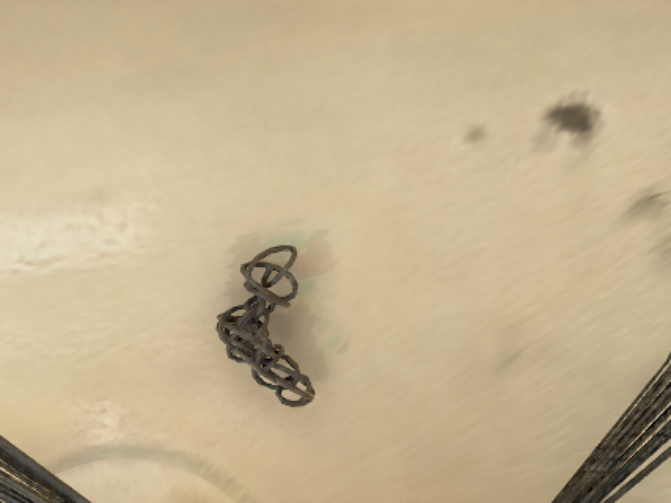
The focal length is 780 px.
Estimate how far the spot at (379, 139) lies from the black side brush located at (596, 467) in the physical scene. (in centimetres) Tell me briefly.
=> 7.2 cm or so.
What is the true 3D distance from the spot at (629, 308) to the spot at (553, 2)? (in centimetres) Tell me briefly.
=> Estimated: 6.0 cm.
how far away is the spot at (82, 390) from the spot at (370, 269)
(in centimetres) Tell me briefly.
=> The distance is about 6.1 cm.
